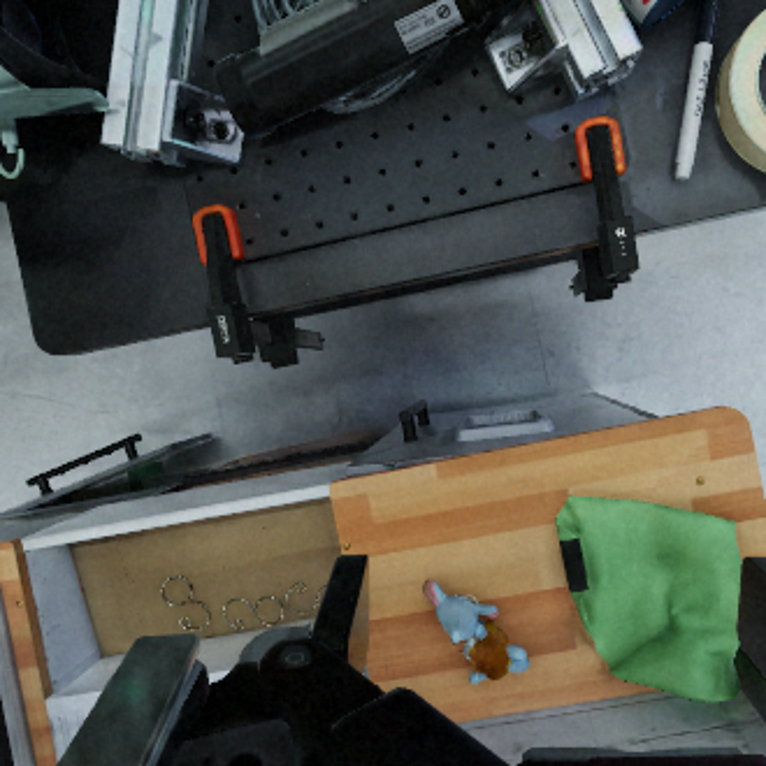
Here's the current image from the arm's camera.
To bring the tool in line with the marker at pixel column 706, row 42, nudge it right.
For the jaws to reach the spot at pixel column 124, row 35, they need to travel 22.7cm to the left, 21.9cm up and 29.6cm forward.
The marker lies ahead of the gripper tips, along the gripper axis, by 30.2cm.
